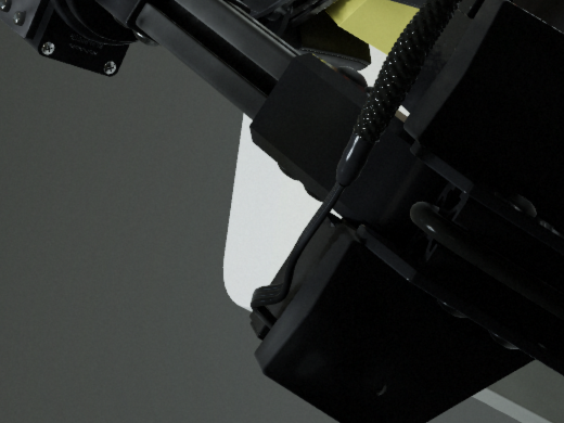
> how far the point at (330, 204) from the point at (491, 291)
Use centimeters. Round it.
4 cm.
> how far the point at (11, 358) from the point at (266, 145)
Use centimeters. Round it.
159 cm.
> how far the point at (53, 90) from the point at (425, 253)
Use centimeters. Round it.
180 cm.
> Which object, the point at (11, 358) or the point at (491, 291), has more distance to the camera?
The point at (11, 358).
